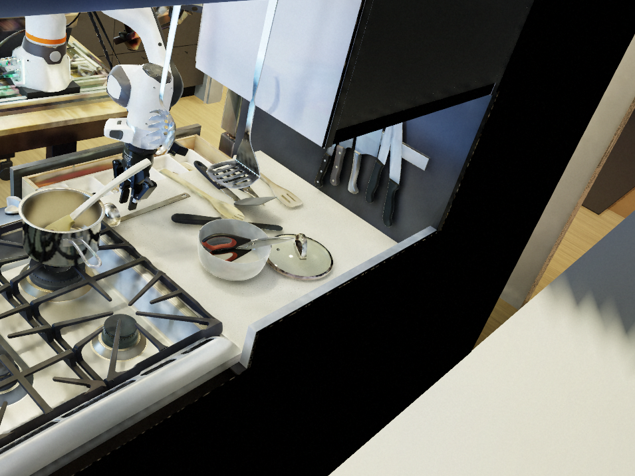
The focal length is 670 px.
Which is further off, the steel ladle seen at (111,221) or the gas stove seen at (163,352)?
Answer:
The steel ladle is further away.
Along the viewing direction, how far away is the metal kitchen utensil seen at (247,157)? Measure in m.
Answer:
Maybe 1.17 m.
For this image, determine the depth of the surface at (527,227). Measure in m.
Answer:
About 2.50 m.
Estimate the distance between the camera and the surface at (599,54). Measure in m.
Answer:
Around 2.00 m.
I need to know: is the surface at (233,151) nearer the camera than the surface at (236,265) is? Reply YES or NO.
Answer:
NO
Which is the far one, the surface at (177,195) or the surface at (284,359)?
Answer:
The surface at (177,195) is deeper.
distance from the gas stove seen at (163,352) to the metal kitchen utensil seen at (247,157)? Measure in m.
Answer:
Roughly 0.41 m.
